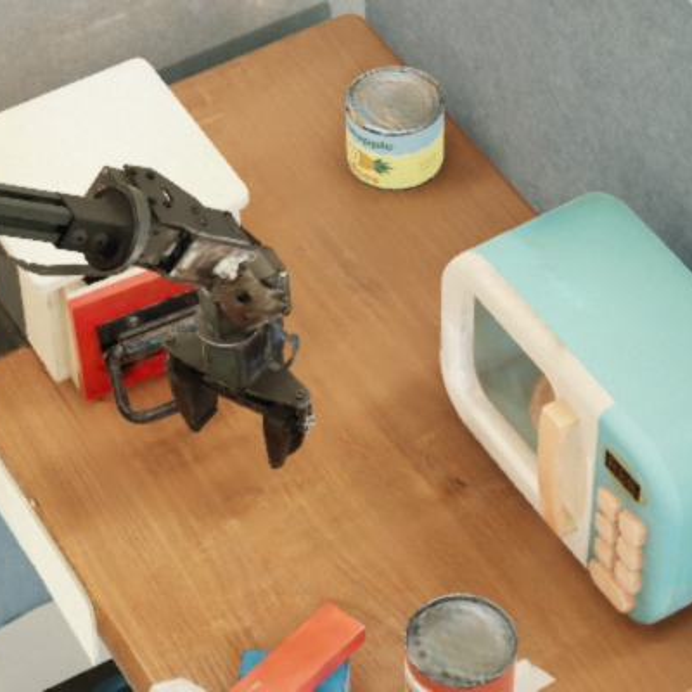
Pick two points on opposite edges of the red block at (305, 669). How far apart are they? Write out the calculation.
Physical span ~ 3.1 cm
Edges: (282, 643), (319, 684)
Span in the image = sqrt((319 - 282)**2 + (684 - 643)**2) = 55 px
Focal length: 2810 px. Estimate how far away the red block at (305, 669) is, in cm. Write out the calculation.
Depth = focal length * physical span / span in the image = 2810 * 3.1 / 55 = 158.4 cm
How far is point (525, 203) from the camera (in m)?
1.84
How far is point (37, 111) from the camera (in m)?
1.77
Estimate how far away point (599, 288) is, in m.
1.58
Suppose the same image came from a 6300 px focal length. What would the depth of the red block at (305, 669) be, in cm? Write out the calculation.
Depth = focal length * physical span / span in the image = 6300 * 3.1 / 55 = 355.1 cm
